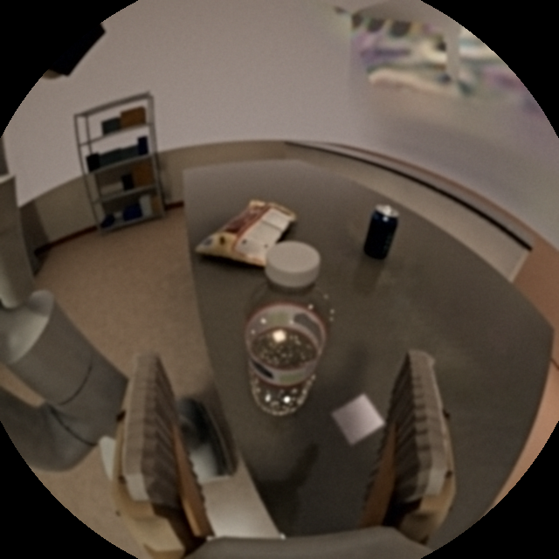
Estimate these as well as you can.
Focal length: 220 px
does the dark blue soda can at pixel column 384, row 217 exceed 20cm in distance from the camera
Yep.
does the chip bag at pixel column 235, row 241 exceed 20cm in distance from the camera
Yep.
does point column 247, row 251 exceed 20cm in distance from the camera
Yep.
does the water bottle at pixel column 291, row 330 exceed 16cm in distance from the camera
Nope.
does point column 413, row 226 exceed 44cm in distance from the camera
Yep.
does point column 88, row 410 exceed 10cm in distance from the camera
Yep.
